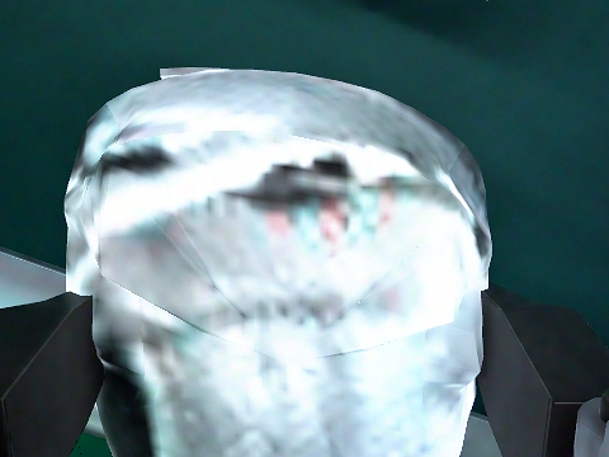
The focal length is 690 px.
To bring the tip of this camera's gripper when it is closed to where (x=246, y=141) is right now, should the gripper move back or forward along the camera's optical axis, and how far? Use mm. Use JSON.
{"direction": "back", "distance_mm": 32}

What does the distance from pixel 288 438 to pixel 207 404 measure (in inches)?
0.57

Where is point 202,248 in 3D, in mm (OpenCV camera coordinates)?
(-16, 3, 110)

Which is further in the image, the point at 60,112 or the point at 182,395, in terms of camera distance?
the point at 60,112

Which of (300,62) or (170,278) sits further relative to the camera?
(300,62)

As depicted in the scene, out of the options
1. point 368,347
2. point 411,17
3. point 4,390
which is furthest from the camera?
point 411,17

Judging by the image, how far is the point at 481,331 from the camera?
118mm

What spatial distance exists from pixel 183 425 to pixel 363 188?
50 millimetres

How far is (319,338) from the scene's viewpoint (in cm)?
11.1

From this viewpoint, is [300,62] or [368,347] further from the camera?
[300,62]

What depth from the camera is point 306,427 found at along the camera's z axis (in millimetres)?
114

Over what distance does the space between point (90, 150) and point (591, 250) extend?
13.0cm

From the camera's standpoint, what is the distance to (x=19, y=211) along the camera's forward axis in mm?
184

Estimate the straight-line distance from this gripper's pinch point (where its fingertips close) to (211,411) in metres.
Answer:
0.04

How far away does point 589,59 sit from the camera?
6.79 inches

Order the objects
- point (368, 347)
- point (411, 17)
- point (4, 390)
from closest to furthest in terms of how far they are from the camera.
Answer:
1. point (4, 390)
2. point (368, 347)
3. point (411, 17)

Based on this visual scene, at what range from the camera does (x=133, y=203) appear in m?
0.11

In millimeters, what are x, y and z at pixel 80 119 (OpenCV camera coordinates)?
(-57, -28, 178)

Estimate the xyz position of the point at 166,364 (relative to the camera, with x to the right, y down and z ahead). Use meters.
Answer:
(-0.023, 0.023, 0.116)

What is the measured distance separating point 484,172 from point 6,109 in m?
0.12

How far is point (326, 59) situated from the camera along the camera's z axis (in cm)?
17.4

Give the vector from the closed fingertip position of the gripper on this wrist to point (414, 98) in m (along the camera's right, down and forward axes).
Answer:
(0.030, -0.043, 0.030)

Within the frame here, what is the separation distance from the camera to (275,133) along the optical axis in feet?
0.37

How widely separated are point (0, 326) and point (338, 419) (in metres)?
0.05

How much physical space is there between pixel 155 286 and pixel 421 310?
0.137 ft

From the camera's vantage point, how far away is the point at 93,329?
0.12 meters

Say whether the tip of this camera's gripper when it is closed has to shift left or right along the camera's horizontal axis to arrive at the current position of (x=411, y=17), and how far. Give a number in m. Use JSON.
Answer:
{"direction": "right", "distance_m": 0.028}
